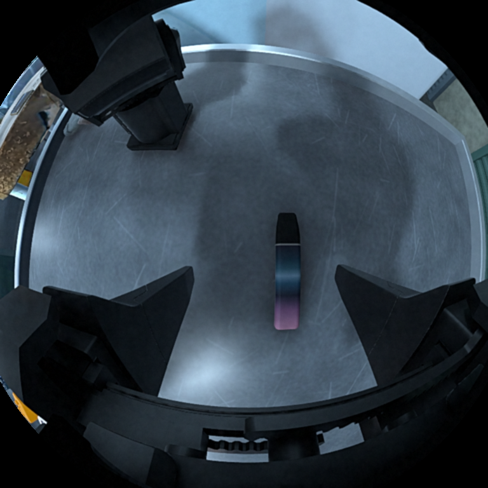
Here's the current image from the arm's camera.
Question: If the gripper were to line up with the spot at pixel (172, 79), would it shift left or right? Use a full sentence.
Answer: In this image, the spot at pixel (172, 79) sits on the gripper's left.

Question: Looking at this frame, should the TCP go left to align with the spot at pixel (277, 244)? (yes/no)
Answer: no

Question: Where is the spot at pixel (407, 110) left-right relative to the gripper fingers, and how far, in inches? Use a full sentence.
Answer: The arm's lateral step to align the jaws with the spot at pixel (407, 110) is 9.8 in right.

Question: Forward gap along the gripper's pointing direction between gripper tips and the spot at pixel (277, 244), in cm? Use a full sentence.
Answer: Counting only the direction the gripper points, the spot at pixel (277, 244) is ahead of the jaw tips by 4.8 cm.

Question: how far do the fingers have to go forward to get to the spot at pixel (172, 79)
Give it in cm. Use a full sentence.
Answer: The forward offset of the spot at pixel (172, 79) from the gripper's fingertips along the gripper's axis is 4.8 cm.

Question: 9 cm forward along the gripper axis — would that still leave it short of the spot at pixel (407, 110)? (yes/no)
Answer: yes

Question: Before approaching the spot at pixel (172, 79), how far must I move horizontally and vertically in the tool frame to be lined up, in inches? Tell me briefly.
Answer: You'd move 2.8 in left and 5.6 in up.

